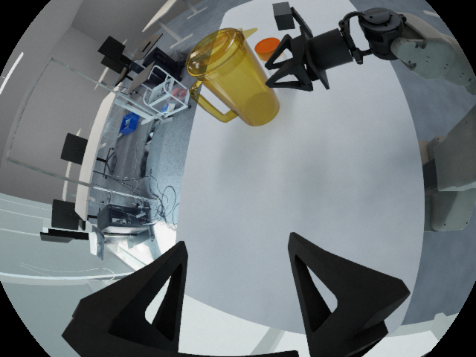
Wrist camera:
Query: Quick check: fingertips to pixel (299, 65), along the approach axis, how far? [millimeters] Spell it out.
Result: One hundred sixty-one millimetres.
Query: Measure the sideways offset of the yellow jug lid at (219, 50) from the jaws. [millimeters] Spell it out.
Result: Left: twenty-six millimetres.
Query: In which lateral direction, left or right, does pixel (290, 65) sit relative to the gripper?
Result: Right.
Query: How far are the pincers' tips from the yellow water jug at (236, 78)? [millimeters] Spell it out.
Result: Three hundred thirty-eight millimetres.
Query: What lateral offset do the fingertips have to make up to be aligned with pixel (299, 65)? [millimeters] Spell it out.
Result: Right: ninety-one millimetres.
